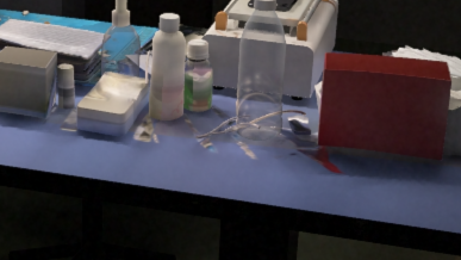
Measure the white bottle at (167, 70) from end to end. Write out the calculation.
Physical size ≈ 15.8 cm
Opposite edges: (165, 120), (170, 13)
Size in pixels = √((170 − 165)² + (120 − 13)²) = 107 px
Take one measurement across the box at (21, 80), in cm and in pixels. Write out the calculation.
Physical size ≈ 10.3 cm
Opposite edges: (20, 114), (23, 47)
Size in pixels = √((23 − 20)² + (114 − 47)²) = 67 px
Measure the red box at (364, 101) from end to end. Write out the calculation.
Physical size ≈ 17.4 cm
Opposite edges: (320, 97), (447, 111)
Size in pixels = √((447 − 320)² + (111 − 97)²) = 128 px
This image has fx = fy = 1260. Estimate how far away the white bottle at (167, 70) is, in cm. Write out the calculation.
Distance = focal length × physical size / size in pixels = 1260 × 15.8 / 107 = 186.1 cm
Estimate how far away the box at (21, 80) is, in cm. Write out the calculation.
Distance = focal length × physical size / size in pixels = 1260 × 10.3 / 67 = 193.7 cm
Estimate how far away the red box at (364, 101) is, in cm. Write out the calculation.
Distance = focal length × physical size / size in pixels = 1260 × 17.4 / 128 = 171.3 cm
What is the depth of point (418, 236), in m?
1.614
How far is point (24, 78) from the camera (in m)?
1.817
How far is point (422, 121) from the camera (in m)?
1.726
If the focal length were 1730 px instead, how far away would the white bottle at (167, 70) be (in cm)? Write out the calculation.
Distance = focal length × physical size / size in pixels = 1730 × 15.8 / 107 = 255.5 cm
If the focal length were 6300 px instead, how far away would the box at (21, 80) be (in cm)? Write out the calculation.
Distance = focal length × physical size / size in pixels = 6300 × 10.3 / 67 = 968.5 cm
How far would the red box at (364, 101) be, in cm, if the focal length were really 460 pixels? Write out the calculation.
Distance = focal length × physical size / size in pixels = 460 × 17.4 / 128 = 62.5 cm
